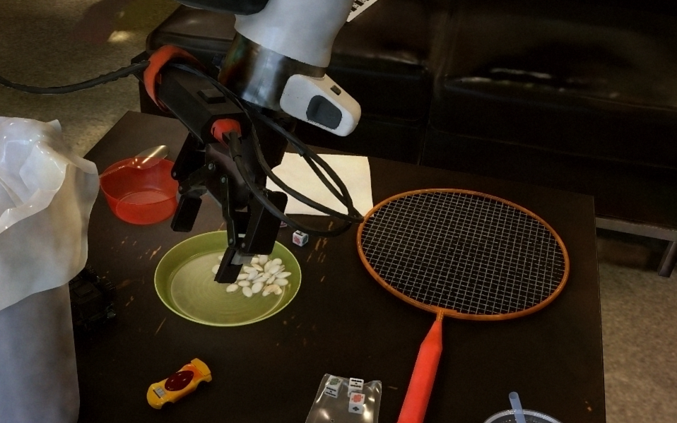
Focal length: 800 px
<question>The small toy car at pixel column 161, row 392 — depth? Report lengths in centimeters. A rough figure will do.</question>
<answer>about 86 centimetres</answer>
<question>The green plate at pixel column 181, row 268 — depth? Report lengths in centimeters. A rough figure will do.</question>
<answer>about 105 centimetres</answer>
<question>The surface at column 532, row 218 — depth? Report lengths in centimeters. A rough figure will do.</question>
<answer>about 119 centimetres</answer>
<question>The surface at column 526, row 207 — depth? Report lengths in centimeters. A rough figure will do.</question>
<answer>about 122 centimetres</answer>
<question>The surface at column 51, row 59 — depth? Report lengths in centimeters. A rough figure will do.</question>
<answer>about 241 centimetres</answer>
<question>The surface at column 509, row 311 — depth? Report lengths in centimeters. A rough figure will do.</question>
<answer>about 102 centimetres</answer>
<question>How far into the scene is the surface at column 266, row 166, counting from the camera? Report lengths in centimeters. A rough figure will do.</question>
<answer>about 60 centimetres</answer>
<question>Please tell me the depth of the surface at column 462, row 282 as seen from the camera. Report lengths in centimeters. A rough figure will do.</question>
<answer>about 107 centimetres</answer>
